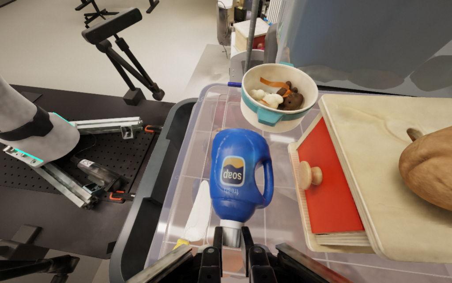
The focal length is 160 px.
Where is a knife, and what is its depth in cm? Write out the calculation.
Position in the image: (193, 229)
Endpoints: (192, 208), (209, 215)
Apparent size = √((209 − 192)² + (215 − 208)²) = 18 px
Physical size ≈ 2.4 cm
Distance from the camera = focal length × physical size / apparent size = 160 × 2.4 / 18 = 21.3 cm
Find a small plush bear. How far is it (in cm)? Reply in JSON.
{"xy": [289, 105], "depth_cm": 29.0}
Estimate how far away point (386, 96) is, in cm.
17.4
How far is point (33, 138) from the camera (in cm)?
46.4
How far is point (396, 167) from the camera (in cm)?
13.0
